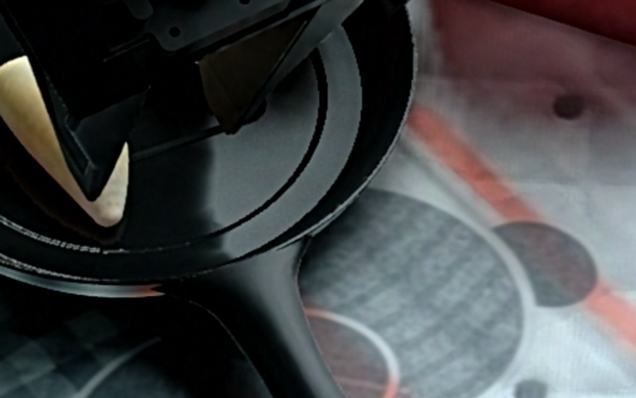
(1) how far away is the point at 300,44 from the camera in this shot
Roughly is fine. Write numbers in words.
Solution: one hundred nineteen centimetres
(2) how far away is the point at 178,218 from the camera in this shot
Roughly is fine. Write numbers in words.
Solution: one hundred twenty-seven centimetres
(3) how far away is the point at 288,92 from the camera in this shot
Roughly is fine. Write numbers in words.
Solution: one hundred thirty centimetres
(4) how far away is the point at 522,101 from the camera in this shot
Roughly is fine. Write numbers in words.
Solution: one hundred thirty centimetres
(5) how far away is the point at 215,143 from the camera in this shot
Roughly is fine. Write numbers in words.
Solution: one hundred twenty-eight centimetres
